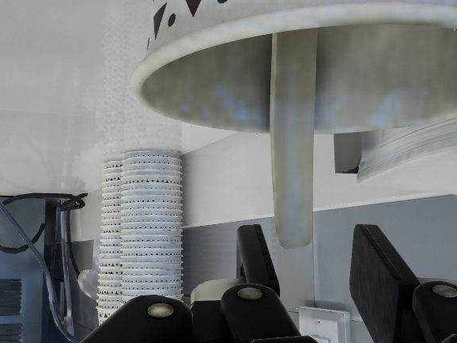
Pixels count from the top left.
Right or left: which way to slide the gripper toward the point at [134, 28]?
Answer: left
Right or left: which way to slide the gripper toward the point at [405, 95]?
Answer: right
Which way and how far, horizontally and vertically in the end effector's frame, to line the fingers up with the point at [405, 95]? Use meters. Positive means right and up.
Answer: (0.027, 0.044)
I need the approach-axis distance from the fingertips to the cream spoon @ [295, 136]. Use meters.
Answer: 0.011
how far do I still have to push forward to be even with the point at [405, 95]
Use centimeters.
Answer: 0.9
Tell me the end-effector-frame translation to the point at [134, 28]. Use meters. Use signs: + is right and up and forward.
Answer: (-0.070, 0.045, 0.253)
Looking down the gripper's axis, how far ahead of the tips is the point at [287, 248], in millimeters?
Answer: 5
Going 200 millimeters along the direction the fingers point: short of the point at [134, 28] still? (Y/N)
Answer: Y
